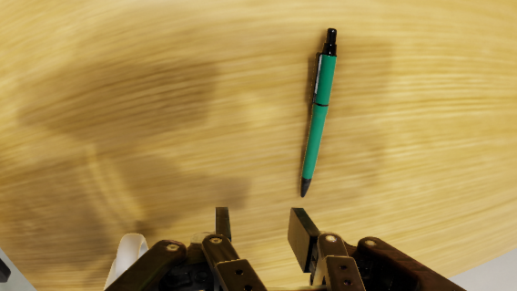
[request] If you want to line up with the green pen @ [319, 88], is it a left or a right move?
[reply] Right, I think.
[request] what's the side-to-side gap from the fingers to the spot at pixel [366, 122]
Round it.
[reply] About 10 centimeters right, I think.
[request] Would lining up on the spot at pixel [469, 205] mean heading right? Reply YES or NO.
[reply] YES.
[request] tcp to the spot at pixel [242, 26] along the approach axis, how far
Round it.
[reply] Roughly 4 centimeters ahead of the tips.
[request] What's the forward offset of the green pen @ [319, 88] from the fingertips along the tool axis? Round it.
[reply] The green pen @ [319, 88]: 4 centimeters.
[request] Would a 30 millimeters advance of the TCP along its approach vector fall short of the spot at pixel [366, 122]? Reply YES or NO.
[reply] YES.
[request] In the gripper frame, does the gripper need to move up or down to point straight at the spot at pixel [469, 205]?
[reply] The gripper should go down.
